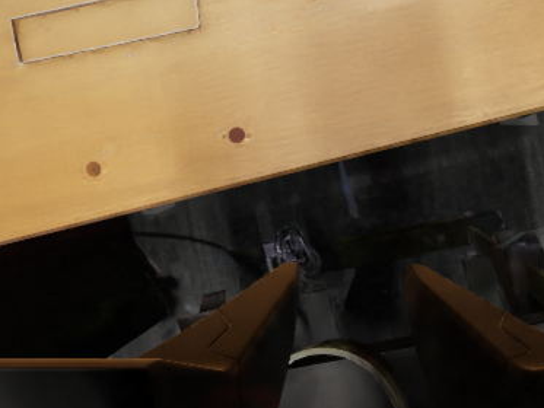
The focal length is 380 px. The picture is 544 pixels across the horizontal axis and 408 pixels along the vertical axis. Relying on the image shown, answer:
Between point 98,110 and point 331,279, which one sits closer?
point 98,110

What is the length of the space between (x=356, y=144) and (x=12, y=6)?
7.80 inches

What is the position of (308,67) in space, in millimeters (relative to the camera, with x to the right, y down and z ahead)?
(20, -70, 194)

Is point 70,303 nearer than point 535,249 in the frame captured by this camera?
No

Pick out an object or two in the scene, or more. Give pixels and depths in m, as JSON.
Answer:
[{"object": "thin curved ring", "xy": [390, 383], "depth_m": 0.187}]

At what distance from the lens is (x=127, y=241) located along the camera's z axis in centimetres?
116.7

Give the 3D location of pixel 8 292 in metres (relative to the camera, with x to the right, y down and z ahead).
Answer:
(-0.479, 0.165, 0.838)

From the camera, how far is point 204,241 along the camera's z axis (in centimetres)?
115.7

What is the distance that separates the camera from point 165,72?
0.214 metres

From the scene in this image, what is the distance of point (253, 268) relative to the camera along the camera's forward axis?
112.5 centimetres

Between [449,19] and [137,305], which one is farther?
[137,305]

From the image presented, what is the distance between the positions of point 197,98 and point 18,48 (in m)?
0.100

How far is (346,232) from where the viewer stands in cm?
104.5

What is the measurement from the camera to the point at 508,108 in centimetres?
16.8

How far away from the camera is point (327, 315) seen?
0.975 metres

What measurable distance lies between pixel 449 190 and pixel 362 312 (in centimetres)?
42.2

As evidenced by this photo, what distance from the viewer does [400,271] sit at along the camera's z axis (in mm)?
1013

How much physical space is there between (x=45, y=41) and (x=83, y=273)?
87.7 centimetres
